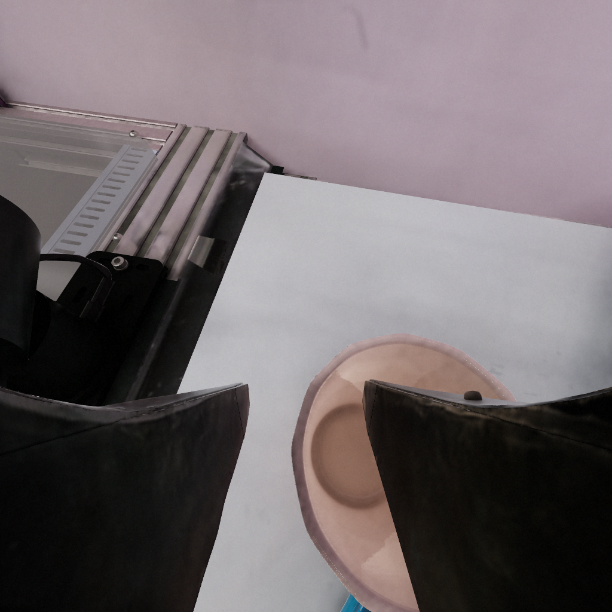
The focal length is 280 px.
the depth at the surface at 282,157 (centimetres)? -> 37.1 cm
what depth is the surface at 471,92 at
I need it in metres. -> 0.276 m
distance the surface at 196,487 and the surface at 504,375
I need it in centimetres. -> 24.1 cm
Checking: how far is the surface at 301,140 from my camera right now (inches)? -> 13.7 in
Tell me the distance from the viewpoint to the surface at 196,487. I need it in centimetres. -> 6.1 cm
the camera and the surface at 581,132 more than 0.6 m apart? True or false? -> false
